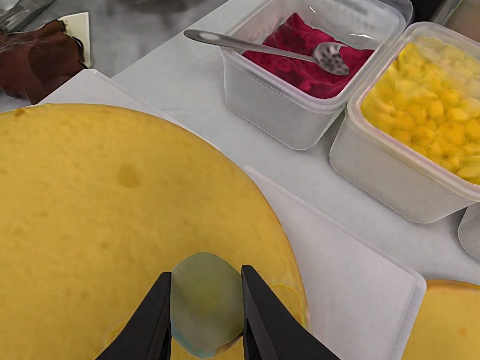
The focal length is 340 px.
Which way is the red fruit tub at (331, 0) from the hand, and how far along each of the hand's axes? 6.3 in to the right, then 3.0 in up, then 14.5 in forward
left or right of the jaws: the yellow diced fruit tub at (433, 201) Right
Looking at this frame, how far are the fingertips from the steel slotted spoon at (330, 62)? 17.0 in
